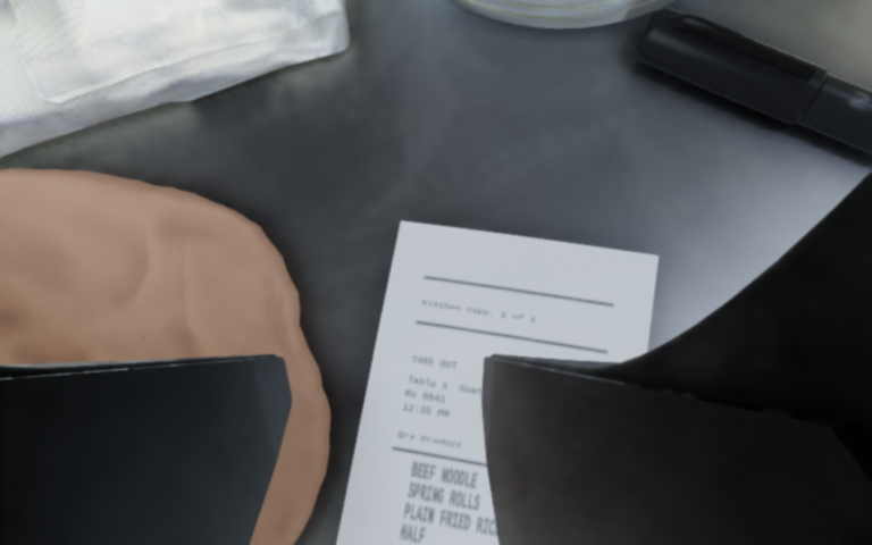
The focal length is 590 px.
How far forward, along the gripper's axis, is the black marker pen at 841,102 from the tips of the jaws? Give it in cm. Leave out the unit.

8.9

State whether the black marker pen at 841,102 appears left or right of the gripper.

right

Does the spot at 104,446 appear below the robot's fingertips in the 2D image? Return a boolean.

True

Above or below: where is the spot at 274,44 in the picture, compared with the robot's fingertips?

Above

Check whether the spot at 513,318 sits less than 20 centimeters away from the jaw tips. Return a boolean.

True

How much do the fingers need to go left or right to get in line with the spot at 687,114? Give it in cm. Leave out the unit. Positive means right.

+8.9

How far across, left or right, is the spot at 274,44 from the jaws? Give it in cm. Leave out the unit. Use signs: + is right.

-4.5

